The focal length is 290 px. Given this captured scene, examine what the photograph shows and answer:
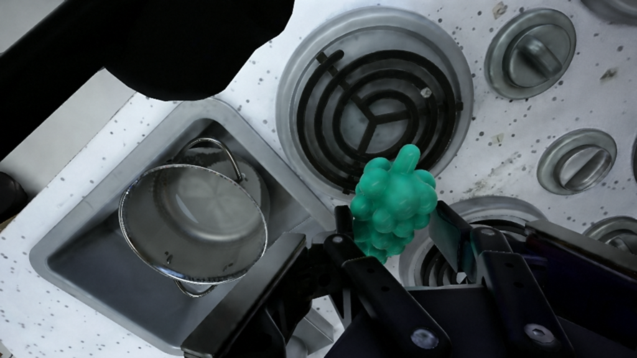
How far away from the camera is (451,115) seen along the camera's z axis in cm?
18.7

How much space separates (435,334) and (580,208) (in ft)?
0.84

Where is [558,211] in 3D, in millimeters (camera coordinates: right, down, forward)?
(198, 26, 241)

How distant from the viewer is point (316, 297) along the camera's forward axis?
11.6 centimetres

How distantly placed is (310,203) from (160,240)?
17.0 cm

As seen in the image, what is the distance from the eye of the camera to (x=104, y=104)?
0.77 m

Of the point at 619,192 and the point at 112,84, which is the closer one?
the point at 619,192

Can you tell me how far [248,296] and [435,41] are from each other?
17.2cm

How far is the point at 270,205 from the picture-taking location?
1.039ft

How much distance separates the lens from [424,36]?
173 mm

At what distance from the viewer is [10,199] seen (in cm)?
77.7

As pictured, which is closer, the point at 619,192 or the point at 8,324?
the point at 619,192

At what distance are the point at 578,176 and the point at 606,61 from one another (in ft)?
0.26

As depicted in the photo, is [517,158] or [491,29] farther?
[517,158]

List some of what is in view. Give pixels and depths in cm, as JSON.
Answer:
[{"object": "silver pot", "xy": [165, 246], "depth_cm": 29.7}, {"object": "hob knob", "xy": [589, 168], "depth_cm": 20.6}]

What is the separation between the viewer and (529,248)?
0.362ft

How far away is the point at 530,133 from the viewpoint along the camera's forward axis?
0.21 m

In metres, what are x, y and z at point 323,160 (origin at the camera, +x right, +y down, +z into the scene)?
(0.003, -0.014, 0.215)
